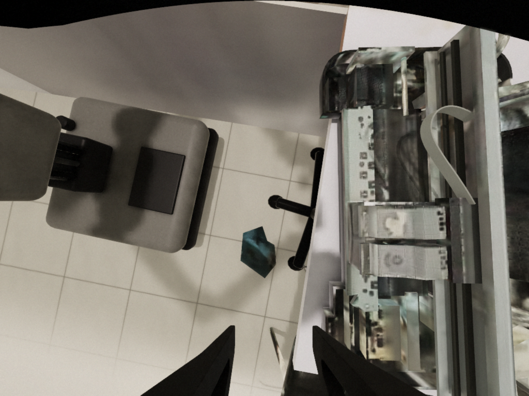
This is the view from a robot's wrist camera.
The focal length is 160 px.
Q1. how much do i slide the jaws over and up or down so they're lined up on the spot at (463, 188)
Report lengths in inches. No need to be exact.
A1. right 7, up 4

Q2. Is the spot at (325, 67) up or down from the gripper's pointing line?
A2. up

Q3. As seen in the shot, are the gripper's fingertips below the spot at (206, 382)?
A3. no

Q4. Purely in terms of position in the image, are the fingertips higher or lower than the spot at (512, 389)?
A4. higher

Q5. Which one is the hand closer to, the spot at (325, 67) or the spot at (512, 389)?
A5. spot at (512, 389)

